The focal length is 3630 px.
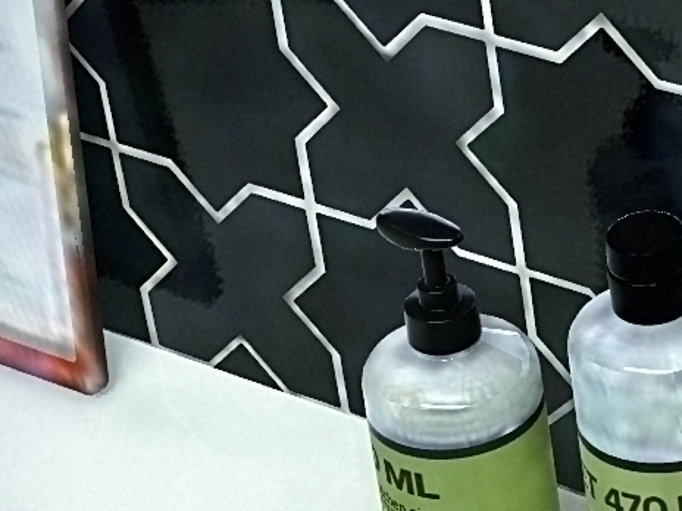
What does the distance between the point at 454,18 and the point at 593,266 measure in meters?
0.110

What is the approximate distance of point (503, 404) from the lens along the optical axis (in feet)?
4.364

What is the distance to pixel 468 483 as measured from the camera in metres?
1.342

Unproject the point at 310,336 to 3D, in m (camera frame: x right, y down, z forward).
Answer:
(-0.013, 0.034, 1.522)

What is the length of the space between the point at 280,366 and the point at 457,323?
0.755 ft

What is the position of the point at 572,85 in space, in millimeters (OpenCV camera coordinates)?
(86, -63, 1344)

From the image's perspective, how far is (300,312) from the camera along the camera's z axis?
1518 millimetres

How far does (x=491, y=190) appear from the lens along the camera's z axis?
140.2 cm

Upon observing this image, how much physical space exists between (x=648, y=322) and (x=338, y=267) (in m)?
0.268

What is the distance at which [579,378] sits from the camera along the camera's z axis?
49.37 inches

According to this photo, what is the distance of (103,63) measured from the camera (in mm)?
1514

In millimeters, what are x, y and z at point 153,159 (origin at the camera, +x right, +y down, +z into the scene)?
(-79, -41, 1527)

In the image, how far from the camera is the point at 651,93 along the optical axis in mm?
1320

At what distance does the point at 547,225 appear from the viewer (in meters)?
1.393

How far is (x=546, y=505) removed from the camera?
136.8 centimetres
